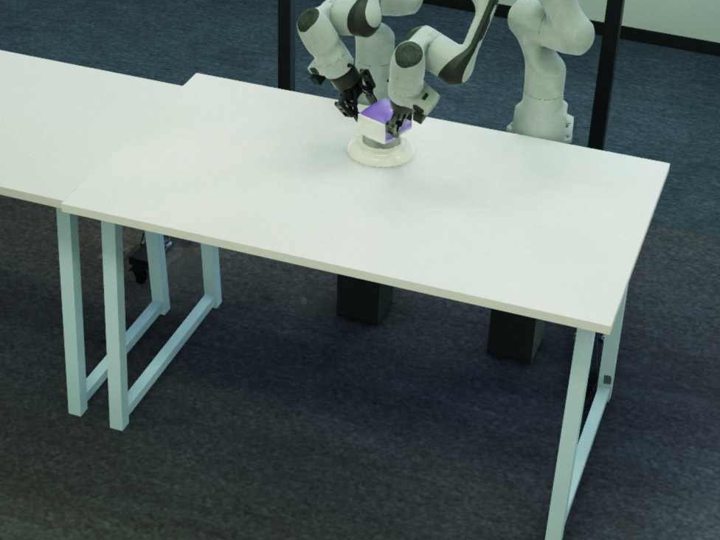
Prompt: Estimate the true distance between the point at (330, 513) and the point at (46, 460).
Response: around 0.81 m

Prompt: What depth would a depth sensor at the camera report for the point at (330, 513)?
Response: around 3.84 m

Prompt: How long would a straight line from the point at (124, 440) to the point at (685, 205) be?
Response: around 2.30 m

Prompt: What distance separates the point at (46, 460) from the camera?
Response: around 3.98 m

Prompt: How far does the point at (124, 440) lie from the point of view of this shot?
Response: around 4.06 m

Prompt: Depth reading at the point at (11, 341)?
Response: around 4.43 m

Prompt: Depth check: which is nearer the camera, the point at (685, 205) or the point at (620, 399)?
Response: the point at (620, 399)

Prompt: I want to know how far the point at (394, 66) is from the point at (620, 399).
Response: around 1.34 m

